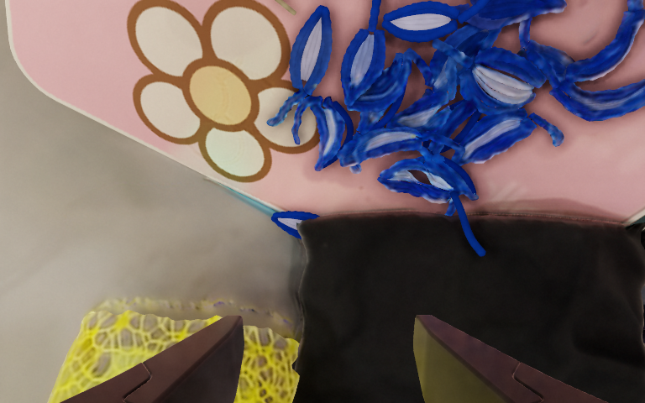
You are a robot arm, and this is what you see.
Along the approach direction, how far is the blue petal seen at (532, 75) past the fingertips?
The blue petal seen at (532, 75): 22.0 cm.

Right or left: which way to slide the gripper toward the blue petal seen at (532, 75)?
Looks like right.

In the direction the gripper is pointing, how far off is pixel (374, 267)?
About 26.3 cm, forward only.

How far left or right of the fingertips is pixel (545, 122)?
15.8 cm right or so.

Estimate how much forward motion is left before the fingertips draw even with pixel (533, 358).
16.9 cm along the approach axis.

